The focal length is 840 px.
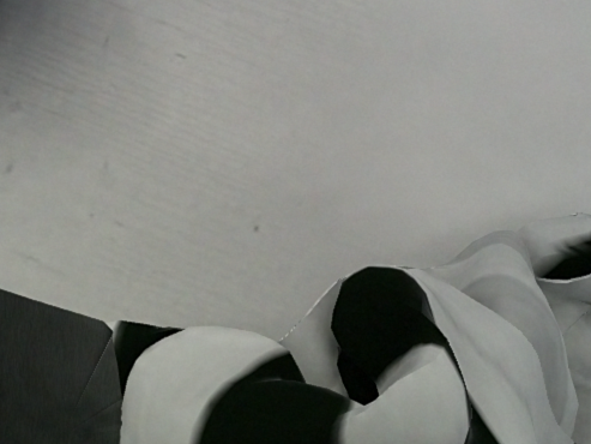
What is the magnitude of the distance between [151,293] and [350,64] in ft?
0.349

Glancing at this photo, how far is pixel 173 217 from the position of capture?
27.2 cm

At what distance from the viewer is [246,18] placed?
0.302 meters

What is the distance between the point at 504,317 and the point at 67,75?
18.0cm

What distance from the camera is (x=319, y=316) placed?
0.169 metres

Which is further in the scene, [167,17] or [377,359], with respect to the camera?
[167,17]

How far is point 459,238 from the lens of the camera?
0.274 metres

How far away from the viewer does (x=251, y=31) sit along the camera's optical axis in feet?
0.983

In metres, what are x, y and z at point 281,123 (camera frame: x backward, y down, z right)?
(-0.287, -0.034, -0.005)

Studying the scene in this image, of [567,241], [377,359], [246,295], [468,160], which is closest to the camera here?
[377,359]

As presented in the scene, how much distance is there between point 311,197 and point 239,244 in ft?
0.094

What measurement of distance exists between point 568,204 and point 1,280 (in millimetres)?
185

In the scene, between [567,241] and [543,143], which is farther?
[543,143]

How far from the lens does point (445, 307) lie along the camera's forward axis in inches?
6.55

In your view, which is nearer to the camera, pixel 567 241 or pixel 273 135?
pixel 567 241

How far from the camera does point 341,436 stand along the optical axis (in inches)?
5.21

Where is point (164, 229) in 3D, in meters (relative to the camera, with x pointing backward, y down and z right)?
(-0.271, 0.003, -0.042)

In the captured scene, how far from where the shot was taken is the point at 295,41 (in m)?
0.299

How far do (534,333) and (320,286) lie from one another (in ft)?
0.311

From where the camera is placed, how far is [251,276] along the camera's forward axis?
26.6 cm

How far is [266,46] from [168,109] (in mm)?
42

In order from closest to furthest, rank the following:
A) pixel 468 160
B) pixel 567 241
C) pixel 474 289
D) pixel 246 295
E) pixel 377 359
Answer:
pixel 377 359
pixel 474 289
pixel 567 241
pixel 246 295
pixel 468 160

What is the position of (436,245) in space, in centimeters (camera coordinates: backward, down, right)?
(-27.2, 0.8, 4.6)
